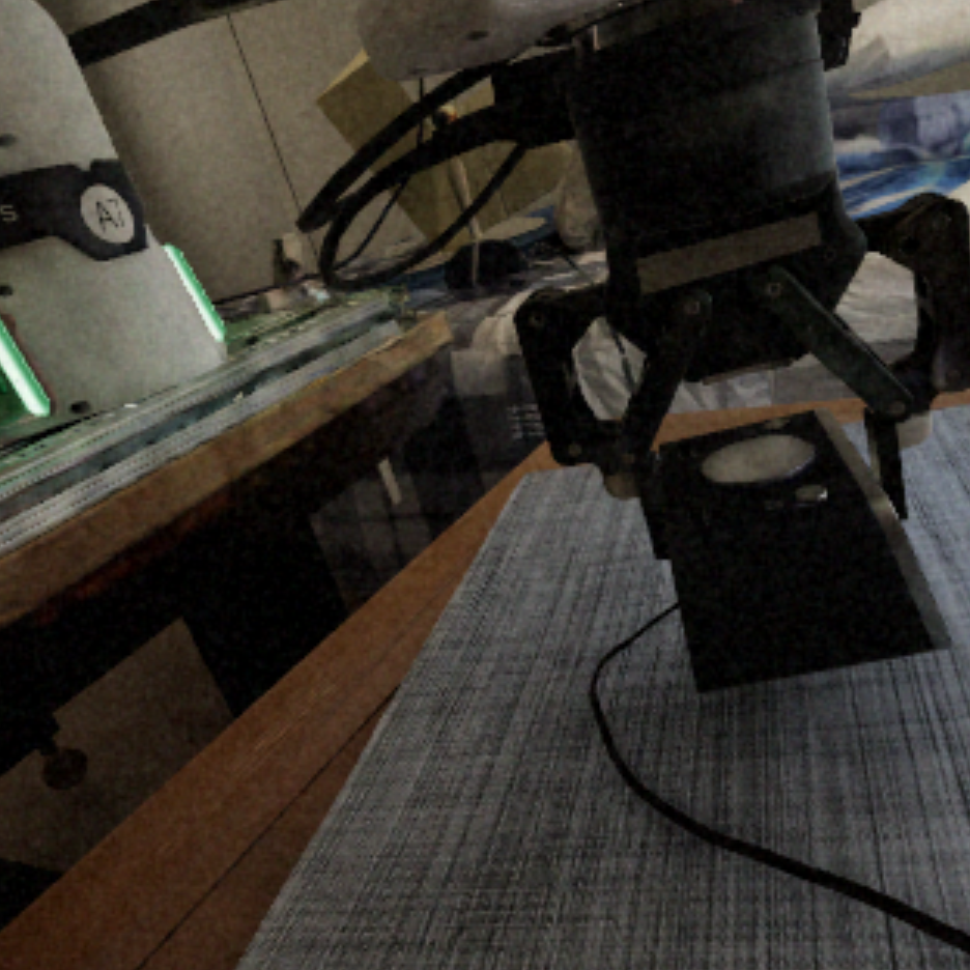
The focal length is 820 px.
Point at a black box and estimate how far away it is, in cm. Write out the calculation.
Position in the image: (822, 589)
Endpoints: (671, 571), (901, 525)
Span in the image = √((901 − 671)² + (571 − 525)²) = 235 px
Real span ≈ 7.0 cm
Distance = focal length × real span ÷ span in the image = 820 × 7.0 ÷ 235 = 24.4 cm
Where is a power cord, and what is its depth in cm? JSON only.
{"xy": [903, 912], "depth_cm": 20.3}
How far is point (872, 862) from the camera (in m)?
0.246
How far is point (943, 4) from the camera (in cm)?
108.5
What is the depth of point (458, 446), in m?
1.033
